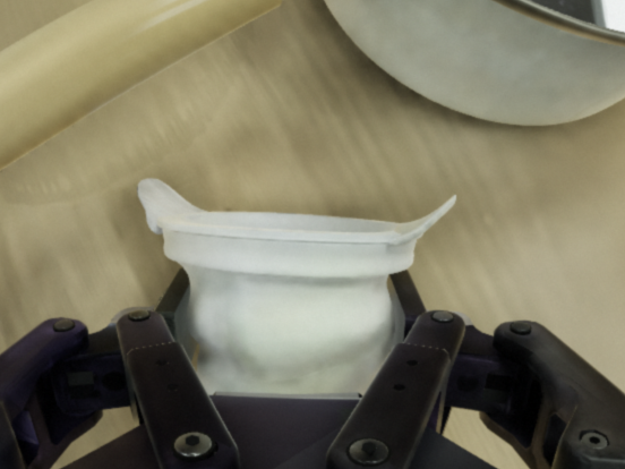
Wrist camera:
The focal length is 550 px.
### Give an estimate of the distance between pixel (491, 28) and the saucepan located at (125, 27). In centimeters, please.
About 9.2 cm, straight-line.

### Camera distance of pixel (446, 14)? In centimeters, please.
Around 13.5 cm.

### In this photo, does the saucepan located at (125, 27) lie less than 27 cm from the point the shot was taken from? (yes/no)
yes

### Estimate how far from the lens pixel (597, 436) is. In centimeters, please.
Roughly 8.0 cm.

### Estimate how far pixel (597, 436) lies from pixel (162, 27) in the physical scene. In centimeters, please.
12.1 cm

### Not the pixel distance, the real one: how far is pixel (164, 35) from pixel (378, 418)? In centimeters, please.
Approximately 9.3 cm.

